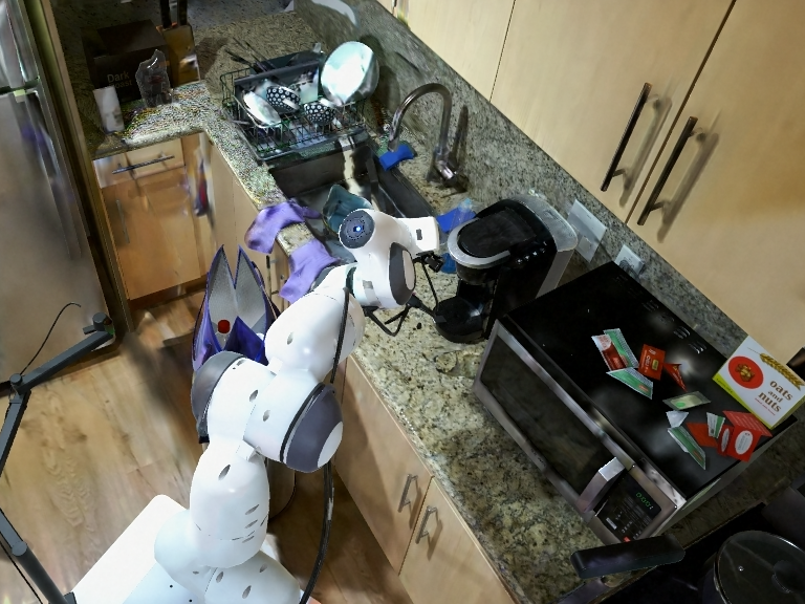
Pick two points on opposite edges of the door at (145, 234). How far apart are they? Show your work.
True span ≈ 29.9 cm
Endpoints: (114, 243), (193, 222)
Span in the image = √((193 - 114)² + (243 - 222)²) = 82 px
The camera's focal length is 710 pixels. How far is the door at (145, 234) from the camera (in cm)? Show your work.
Depth = focal length · true span / span in the image = 710 · 29.9 / 82 = 258.9 cm
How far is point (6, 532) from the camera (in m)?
1.22
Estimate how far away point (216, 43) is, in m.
2.66
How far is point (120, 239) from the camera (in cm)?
255.6
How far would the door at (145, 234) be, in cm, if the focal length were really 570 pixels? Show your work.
Depth = focal length · true span / span in the image = 570 · 29.9 / 82 = 207.8 cm
